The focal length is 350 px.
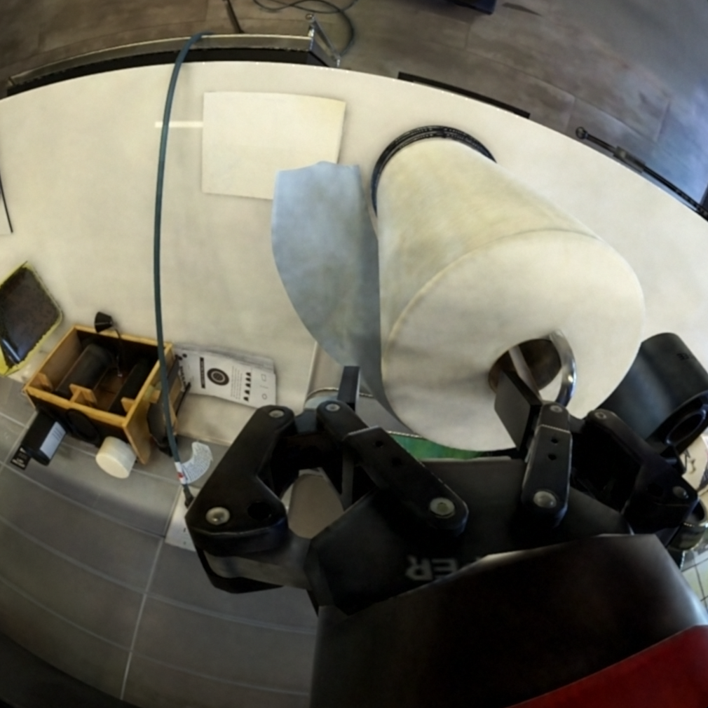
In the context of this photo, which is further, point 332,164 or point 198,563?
point 198,563

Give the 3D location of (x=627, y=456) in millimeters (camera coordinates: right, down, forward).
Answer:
(90, 35, 89)

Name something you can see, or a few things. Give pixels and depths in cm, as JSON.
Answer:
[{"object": "wire paper towel holder", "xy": [416, 131], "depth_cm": 33.6}, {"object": "white paper sheet", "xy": [242, 153], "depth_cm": 37.4}, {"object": "printed paper", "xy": [246, 378], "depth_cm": 62.9}]

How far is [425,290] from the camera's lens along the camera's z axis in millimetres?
134

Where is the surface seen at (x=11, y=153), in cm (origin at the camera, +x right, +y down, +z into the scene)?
(-60.2, -33.6, 32.9)

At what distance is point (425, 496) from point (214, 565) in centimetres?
5.3

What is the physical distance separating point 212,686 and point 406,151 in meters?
0.72

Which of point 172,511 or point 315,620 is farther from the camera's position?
point 172,511

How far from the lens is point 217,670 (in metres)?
0.33

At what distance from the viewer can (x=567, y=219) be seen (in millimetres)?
127

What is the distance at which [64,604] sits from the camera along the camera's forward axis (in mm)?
316

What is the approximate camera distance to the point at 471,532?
0.07 metres

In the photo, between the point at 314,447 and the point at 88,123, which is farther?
the point at 88,123

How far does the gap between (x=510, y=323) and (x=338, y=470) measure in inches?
3.68

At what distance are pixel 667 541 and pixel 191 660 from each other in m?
0.57

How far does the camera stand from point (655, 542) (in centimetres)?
3.6

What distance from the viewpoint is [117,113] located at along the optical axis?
12.73 inches

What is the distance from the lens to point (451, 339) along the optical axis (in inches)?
5.86
